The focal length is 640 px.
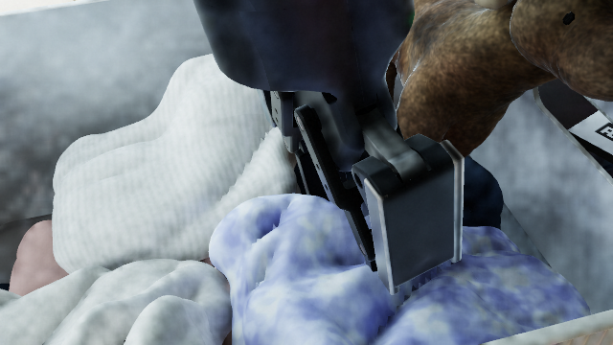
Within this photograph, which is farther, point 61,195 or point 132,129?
point 132,129

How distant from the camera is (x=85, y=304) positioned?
28.9cm

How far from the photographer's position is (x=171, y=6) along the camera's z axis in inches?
15.62

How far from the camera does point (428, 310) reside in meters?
0.26

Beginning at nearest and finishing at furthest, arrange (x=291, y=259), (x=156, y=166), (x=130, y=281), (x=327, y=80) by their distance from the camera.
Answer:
(x=327, y=80)
(x=291, y=259)
(x=130, y=281)
(x=156, y=166)

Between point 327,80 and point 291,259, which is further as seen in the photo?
point 291,259

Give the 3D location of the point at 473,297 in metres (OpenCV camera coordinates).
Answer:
(0.070, 0.052, 0.267)

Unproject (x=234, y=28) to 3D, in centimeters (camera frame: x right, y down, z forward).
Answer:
(-2.3, -4.5, 19.8)

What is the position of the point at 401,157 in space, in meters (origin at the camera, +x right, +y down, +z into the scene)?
(0.030, -0.005, 0.204)

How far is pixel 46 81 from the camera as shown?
0.40 metres

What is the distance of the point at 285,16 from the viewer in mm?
188

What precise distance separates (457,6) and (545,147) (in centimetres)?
10.6

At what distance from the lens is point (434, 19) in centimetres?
35.4

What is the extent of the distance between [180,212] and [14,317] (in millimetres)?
91

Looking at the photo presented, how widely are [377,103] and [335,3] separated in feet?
0.14

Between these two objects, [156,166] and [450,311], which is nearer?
[450,311]

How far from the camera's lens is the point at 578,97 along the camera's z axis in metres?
0.54

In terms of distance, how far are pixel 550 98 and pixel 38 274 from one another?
416mm

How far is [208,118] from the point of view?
1.191 ft

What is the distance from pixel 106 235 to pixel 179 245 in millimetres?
37

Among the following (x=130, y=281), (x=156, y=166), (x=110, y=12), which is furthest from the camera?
(x=110, y=12)

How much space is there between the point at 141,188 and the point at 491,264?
18.4 centimetres

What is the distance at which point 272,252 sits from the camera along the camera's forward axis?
0.28 meters
